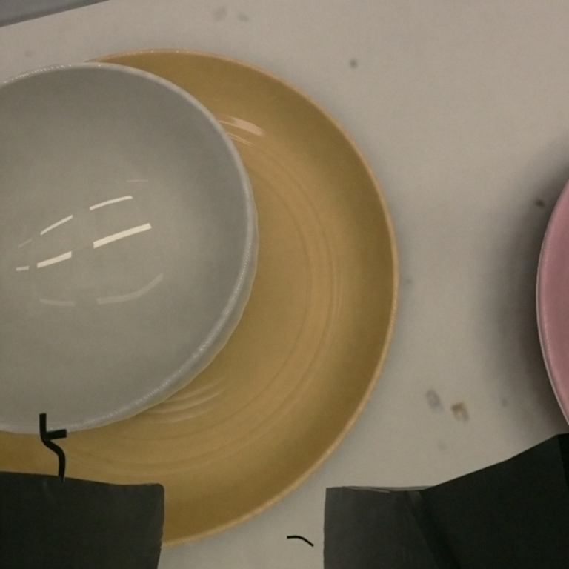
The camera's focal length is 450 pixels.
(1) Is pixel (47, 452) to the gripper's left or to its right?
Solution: left
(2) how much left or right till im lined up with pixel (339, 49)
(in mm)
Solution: 36 mm to the right
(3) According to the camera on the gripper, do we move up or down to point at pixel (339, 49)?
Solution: up
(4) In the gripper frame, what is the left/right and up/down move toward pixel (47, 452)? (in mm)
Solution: 85 mm to the left; 64 mm down
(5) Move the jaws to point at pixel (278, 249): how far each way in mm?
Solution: 6 mm to the right; 8 mm up
